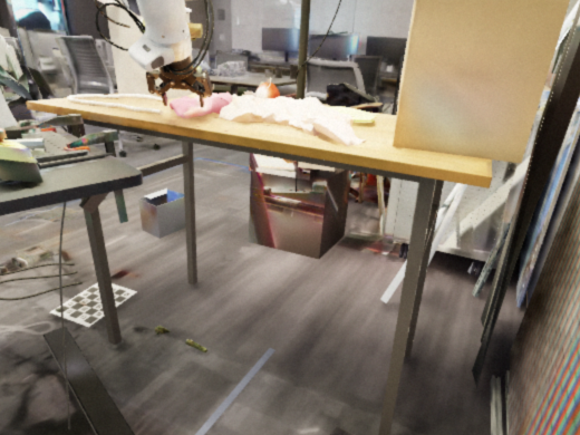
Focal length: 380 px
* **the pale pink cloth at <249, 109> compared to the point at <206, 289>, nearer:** the pale pink cloth at <249, 109>
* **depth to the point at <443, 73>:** 0.74 m
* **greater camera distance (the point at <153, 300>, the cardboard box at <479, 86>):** the point at <153, 300>
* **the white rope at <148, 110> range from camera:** 1.02 m
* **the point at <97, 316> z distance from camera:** 1.63 m
